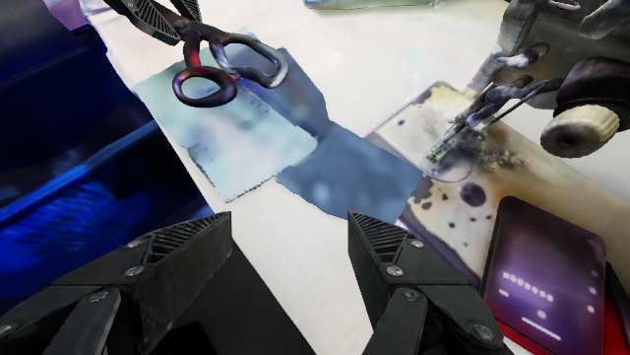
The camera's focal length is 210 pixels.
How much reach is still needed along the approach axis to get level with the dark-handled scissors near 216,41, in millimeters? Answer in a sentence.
For the fingertips to be even with the dark-handled scissors near 216,41, the arm must advance 133 millimeters.
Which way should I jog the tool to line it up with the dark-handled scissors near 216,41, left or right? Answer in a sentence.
To center on the dark-handled scissors near 216,41, the arm must translate left.
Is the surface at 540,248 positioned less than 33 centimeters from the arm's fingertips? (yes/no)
yes
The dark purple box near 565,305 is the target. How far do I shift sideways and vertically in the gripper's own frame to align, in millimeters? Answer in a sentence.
To center the dark purple box near 565,305 on the tool axis, the gripper moves 225 millimeters to the right and 84 millimeters down.
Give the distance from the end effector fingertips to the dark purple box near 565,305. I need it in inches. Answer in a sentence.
The dark purple box near 565,305 sits 9.6 inches from the gripper's fingertips.
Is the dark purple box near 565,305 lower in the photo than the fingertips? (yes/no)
Yes.
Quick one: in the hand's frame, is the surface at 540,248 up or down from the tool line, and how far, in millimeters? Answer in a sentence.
The gripper's vertical error to the surface at 540,248, expressed in its own frame, is 44 millimeters down.
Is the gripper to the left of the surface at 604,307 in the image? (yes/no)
yes
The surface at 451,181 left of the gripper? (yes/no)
no
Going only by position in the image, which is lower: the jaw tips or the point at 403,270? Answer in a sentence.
In the image, the point at 403,270 appears lower than the jaw tips.
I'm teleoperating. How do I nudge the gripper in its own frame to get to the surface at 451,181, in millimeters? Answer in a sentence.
Measured from the fingertips in the end effector's frame, the surface at 451,181 lies 167 millimeters to the right, 12 millimeters up and 110 millimeters forward.
